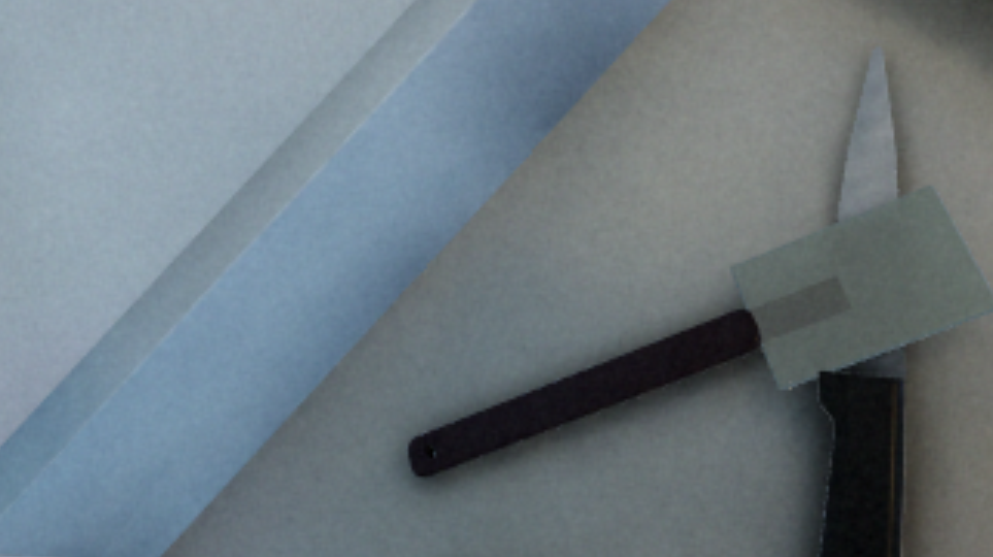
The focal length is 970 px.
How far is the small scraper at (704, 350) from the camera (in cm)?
37.8
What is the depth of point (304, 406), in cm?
44.4
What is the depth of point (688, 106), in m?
0.429
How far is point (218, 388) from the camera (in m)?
0.395
